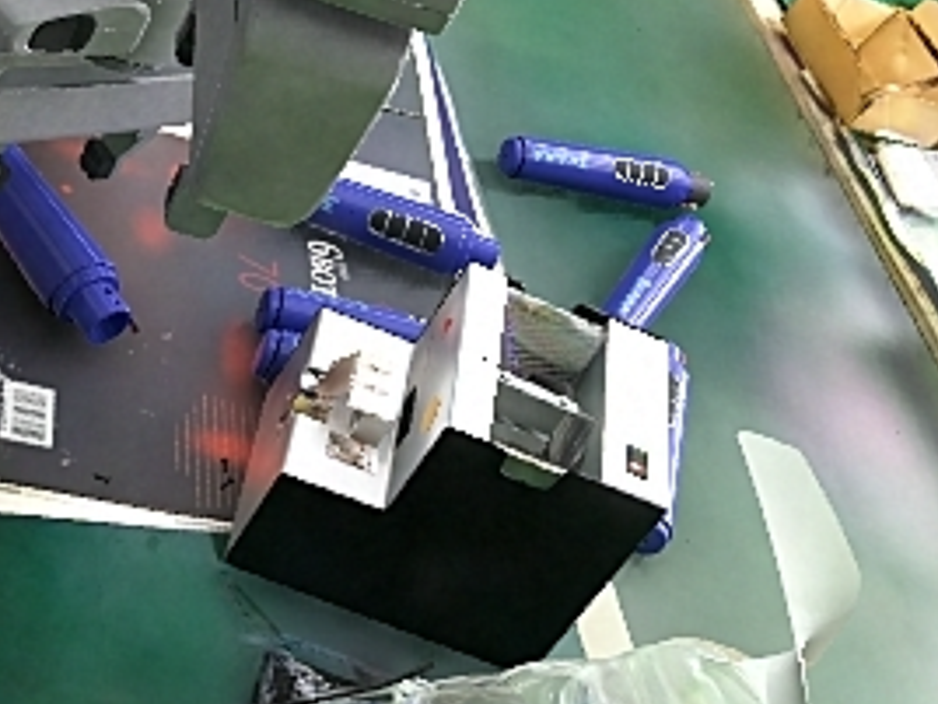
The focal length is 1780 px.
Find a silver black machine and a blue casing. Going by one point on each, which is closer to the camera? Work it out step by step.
Silver black machine: at (456, 485), depth ≈ 85.9 cm
Blue casing: at (36, 225), depth ≈ 95.3 cm
Depths: 85.9 < 95.3
Answer: silver black machine
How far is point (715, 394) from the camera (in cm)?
124.8
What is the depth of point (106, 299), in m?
0.940
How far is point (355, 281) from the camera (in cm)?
111.5
